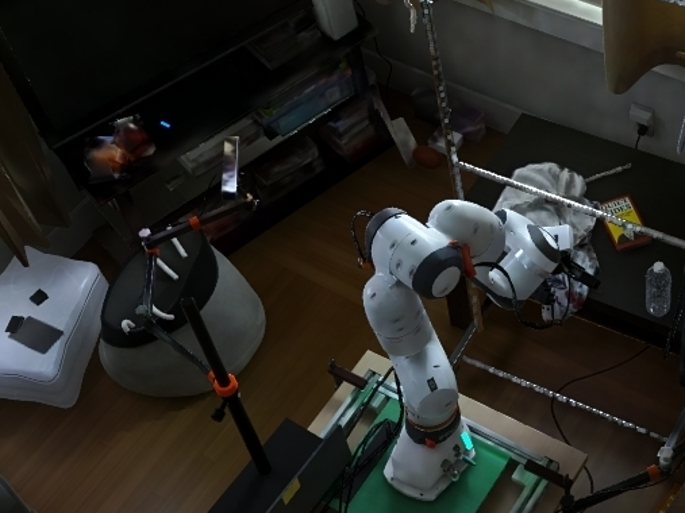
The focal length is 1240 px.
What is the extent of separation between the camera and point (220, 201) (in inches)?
167.89

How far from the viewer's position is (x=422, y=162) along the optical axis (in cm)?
436.2

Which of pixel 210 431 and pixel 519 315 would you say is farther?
pixel 210 431

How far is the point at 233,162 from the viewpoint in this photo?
9.207 feet

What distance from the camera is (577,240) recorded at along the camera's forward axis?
3459mm

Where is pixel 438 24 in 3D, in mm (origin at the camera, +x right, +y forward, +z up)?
(327, 4239, 796)

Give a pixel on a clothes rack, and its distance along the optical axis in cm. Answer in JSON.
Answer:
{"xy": [443, 104], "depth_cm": 307.1}

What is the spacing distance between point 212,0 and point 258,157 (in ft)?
1.962

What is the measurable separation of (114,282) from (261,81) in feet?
2.603

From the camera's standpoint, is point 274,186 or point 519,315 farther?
point 274,186

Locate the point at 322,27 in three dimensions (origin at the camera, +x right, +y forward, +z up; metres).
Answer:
(-0.067, 4.114, 0.757)

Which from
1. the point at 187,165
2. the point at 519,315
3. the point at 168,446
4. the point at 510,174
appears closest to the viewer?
the point at 519,315

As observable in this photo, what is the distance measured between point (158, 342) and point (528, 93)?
1.490m

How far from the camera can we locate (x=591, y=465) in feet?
11.827

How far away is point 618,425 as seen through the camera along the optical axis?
3.663 meters

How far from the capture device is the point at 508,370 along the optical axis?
12.630ft

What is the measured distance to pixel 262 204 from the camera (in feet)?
14.396

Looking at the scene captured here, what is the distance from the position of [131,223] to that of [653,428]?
1742 mm

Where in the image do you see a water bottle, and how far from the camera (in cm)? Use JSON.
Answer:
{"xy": [657, 290], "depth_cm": 322.8}
